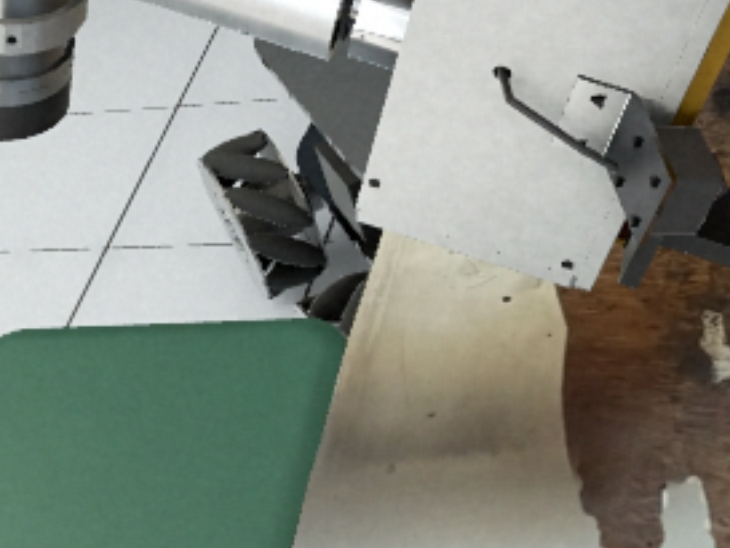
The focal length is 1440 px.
Distance between the spot at pixel column 127, row 268 and the spot at pixel column 643, row 543 please
I need it in cm. Just the number.
Answer:
134.2
Which sits in front relative to the camera, the spot at pixel column 442, row 316 or the spot at pixel column 183, row 370?
Answer:
spot at pixel column 442, row 316
What is the depth value of the spot at pixel column 592, row 410? I need it in cm. Just the number.
Answer:
55.0
Which is at a greater distance from the camera, the spot at pixel column 549, row 121 or the spot at pixel column 643, row 543?
Answer:
spot at pixel column 643, row 543
How do the spot at pixel column 127, row 268 and the spot at pixel column 437, row 421 compare, which is closer to the camera?
Answer:
spot at pixel column 437, row 421
